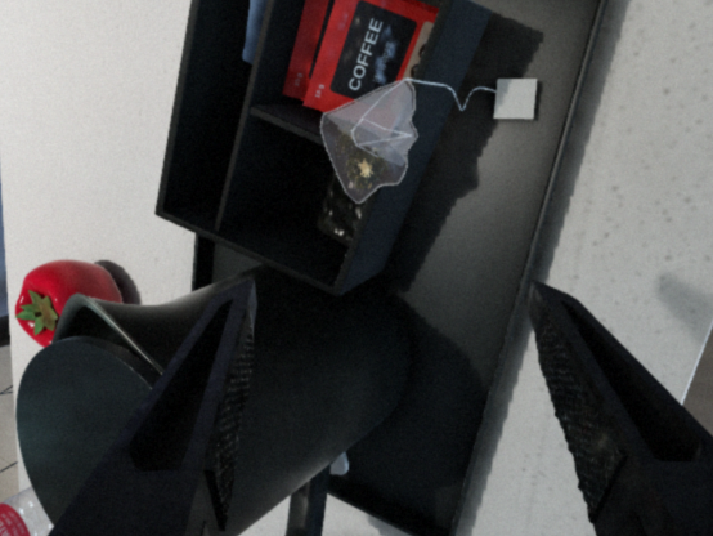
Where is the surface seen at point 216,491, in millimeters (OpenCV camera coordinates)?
(-21, 33, 79)

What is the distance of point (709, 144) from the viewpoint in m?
0.269

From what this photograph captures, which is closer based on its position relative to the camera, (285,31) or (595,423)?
(595,423)

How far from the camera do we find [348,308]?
315 millimetres

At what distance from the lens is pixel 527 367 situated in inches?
12.96

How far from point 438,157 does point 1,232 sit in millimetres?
1750

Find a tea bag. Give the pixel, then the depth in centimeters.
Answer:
(358, 151), 25.4 centimeters

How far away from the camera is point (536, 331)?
12.2cm

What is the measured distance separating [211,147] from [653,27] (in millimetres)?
241

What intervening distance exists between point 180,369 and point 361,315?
0.228 meters

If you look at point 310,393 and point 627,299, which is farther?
point 627,299

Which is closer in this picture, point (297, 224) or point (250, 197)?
point (250, 197)

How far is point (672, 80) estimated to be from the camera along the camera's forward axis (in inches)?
10.69

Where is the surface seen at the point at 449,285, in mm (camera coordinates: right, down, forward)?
(58, 11, 338)

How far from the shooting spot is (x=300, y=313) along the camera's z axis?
0.940 feet

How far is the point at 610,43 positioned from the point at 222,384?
27.7 cm

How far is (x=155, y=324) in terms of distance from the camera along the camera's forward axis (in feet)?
0.777

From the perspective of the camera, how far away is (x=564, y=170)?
30.1cm
